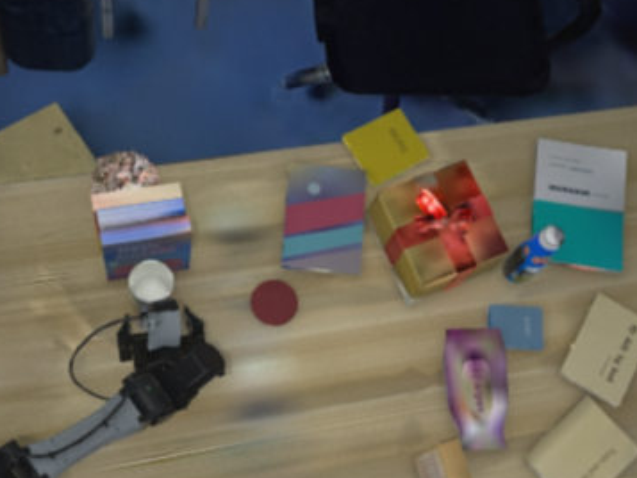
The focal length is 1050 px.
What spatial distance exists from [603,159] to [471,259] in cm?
42.9

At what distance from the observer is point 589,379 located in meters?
2.003

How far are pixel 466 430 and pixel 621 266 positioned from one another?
1.591 feet

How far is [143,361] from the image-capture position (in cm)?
176.3

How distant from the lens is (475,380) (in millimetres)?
1930

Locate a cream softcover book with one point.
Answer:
[582,437]

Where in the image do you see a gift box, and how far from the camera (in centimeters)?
[418,225], 192.2 centimeters

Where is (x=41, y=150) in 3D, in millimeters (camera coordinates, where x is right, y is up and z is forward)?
(-602, 191, 2331)

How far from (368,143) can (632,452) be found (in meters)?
0.790

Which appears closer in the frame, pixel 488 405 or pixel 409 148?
pixel 488 405

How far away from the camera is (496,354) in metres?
1.948

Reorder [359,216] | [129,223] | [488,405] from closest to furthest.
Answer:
[129,223] < [488,405] < [359,216]

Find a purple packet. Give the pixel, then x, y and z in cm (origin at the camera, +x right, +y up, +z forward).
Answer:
(473, 403), at (28.7, -30.4, 191.4)

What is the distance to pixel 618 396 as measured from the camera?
199.7 cm

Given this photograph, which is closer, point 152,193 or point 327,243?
point 152,193

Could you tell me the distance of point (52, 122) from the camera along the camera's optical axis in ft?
7.735

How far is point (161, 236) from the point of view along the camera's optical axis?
69.88 inches

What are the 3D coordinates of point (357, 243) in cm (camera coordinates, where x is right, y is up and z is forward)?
(7.6, -0.9, 202.4)

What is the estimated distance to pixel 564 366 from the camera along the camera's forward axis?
78.84 inches

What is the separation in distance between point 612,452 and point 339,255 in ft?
2.102

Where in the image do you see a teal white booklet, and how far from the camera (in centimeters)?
(580, 202), 212.2 centimeters
